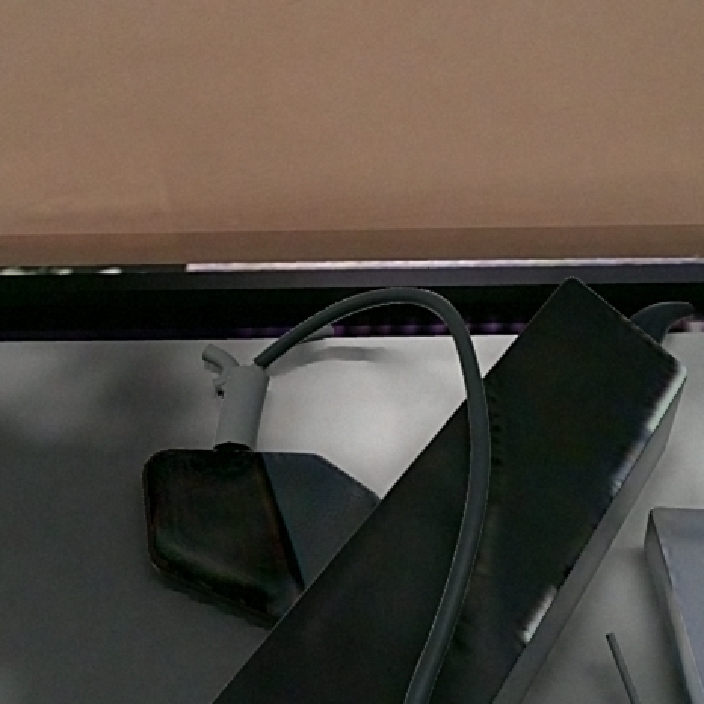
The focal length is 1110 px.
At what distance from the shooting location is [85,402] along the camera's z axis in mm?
497

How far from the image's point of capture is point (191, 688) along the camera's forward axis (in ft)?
1.359

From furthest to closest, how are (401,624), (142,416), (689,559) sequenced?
(142,416) > (689,559) > (401,624)

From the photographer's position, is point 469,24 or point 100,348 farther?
point 469,24

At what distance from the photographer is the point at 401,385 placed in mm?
480

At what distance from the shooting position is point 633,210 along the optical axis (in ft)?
1.609

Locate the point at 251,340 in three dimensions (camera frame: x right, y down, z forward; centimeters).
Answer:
(-4.5, -0.5, 50.6)

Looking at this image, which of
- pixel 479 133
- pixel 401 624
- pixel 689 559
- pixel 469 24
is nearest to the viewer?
pixel 401 624

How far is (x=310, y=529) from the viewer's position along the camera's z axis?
0.430 m

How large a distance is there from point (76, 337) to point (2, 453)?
69 millimetres

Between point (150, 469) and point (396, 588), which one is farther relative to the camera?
point (150, 469)

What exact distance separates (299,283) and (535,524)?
0.558 ft

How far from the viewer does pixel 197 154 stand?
0.551 metres

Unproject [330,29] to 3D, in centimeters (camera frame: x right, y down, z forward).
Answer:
(-1.2, -17.4, 59.7)

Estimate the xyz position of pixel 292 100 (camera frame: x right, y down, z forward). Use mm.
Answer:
(-31, -129, 567)

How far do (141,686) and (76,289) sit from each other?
0.600ft

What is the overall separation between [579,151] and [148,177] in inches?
8.21

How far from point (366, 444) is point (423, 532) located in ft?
0.307

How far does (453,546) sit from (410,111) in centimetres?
25.8

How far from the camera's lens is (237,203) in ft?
1.722

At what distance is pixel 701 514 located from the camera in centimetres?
39.5

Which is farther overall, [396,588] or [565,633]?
[565,633]

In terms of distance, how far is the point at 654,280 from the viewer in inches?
18.49
